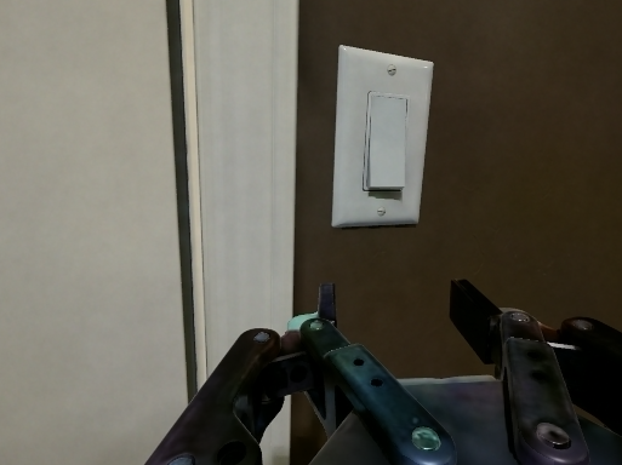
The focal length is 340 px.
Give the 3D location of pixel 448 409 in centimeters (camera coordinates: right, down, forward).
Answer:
(3.3, 4.3, 8.0)

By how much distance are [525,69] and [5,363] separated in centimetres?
40.6

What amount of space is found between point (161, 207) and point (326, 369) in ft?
0.49

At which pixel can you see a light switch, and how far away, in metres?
[389, 127], 0.228 metres

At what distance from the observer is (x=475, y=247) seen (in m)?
0.29

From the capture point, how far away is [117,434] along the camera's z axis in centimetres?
22.1

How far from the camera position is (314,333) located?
112 millimetres

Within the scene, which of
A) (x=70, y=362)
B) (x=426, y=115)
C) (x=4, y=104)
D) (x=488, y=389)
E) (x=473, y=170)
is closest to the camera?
(x=488, y=389)

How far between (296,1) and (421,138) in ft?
0.40

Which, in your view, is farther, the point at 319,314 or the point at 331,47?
the point at 331,47

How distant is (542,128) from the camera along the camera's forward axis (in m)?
0.29

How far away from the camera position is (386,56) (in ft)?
0.72

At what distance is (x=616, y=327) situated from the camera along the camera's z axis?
40.1cm

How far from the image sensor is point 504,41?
0.25 m

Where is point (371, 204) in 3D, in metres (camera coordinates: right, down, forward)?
(0.045, -0.021, 0.239)

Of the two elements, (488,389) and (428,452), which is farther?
(488,389)

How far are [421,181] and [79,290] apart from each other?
0.759ft

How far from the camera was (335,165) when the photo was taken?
22.7 centimetres
